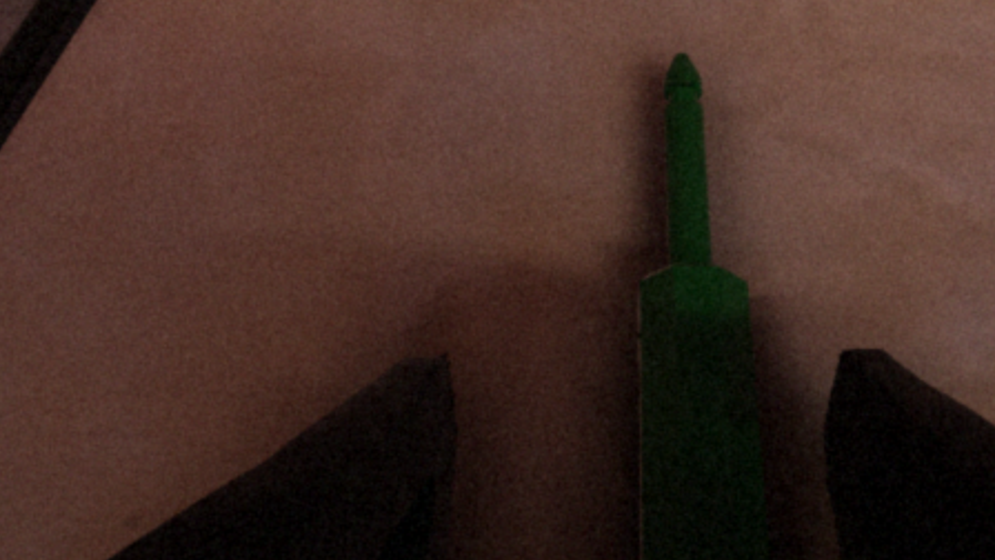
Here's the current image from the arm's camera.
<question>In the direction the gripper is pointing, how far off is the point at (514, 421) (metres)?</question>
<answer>0.012 metres</answer>
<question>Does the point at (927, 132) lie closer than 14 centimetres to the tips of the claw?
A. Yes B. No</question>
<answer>A</answer>
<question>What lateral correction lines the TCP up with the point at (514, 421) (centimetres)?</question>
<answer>left: 1.8 centimetres</answer>
